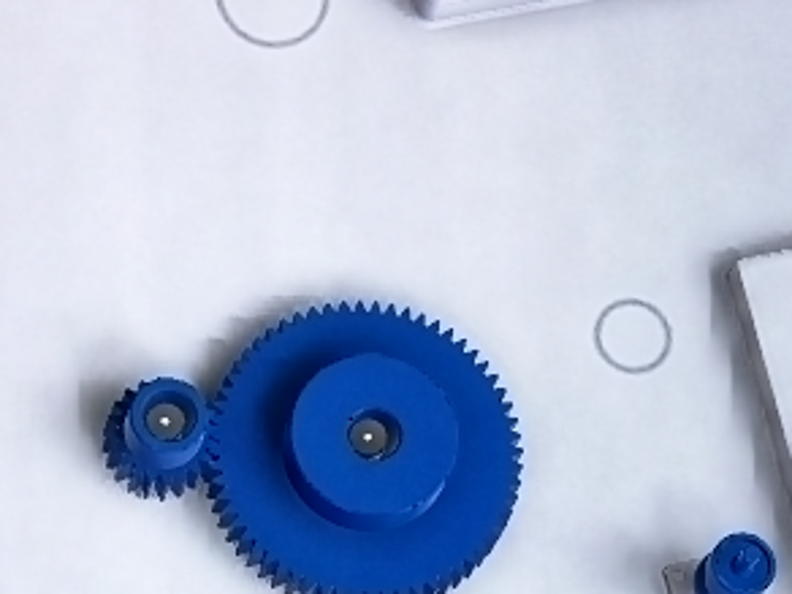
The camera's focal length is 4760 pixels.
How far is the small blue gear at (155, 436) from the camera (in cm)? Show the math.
Physical span: about 2.2 cm
Edges: (108, 415), (211, 461)
Span in pixels = sqrt((211 - 108)^2 + (461 - 415)^2) = 113 px
Distance from the camera = focal length * physical span / span in pixels = 4760 * 2.2 / 113 = 92.7 cm
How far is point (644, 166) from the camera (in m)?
0.97
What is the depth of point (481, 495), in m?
0.93
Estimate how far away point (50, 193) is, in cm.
94.9
